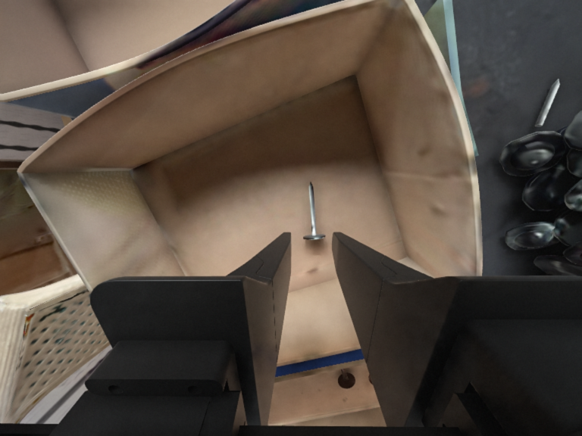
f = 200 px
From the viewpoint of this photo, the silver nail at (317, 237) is 5.4in away.
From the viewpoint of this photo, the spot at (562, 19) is 4.6in away.
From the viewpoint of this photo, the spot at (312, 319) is 5.2in away.
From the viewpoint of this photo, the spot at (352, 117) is 5.2in away.
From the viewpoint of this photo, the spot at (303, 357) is 4.3in away.
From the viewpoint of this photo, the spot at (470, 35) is 4.7in away.
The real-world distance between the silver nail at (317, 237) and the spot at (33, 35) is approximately 7.5in.
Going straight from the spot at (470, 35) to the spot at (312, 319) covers 7.8in.
